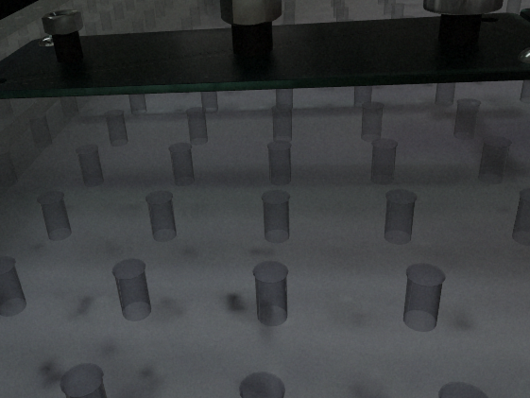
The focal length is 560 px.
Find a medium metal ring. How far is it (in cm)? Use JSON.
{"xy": [262, 6], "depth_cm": 18.6}
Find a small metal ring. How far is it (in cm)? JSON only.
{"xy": [73, 19], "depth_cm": 20.3}
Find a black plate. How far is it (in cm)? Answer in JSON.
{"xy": [492, 51], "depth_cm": 17.7}
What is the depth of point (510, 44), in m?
0.18
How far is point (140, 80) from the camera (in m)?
0.18
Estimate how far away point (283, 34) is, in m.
0.22
